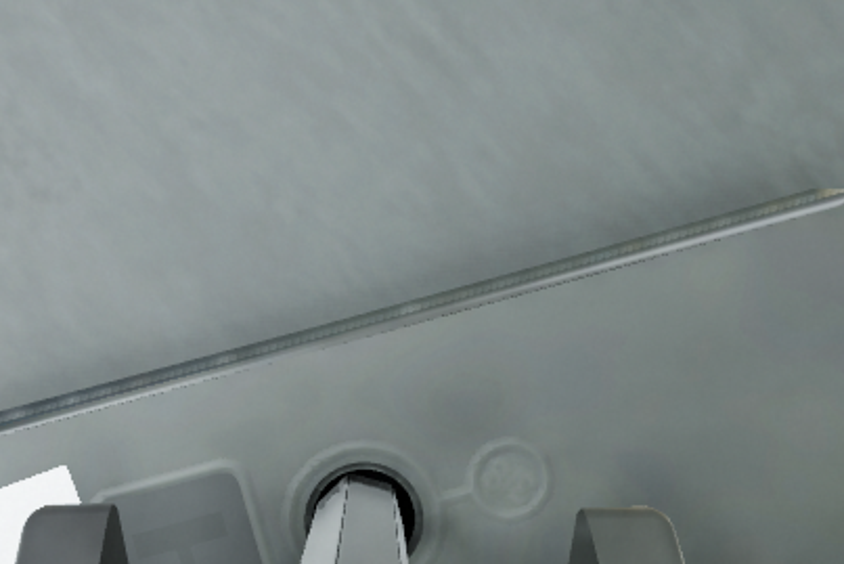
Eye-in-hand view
**What distance is the surface at (x=371, y=139) from the robot's fingertips in mm?**
90 millimeters

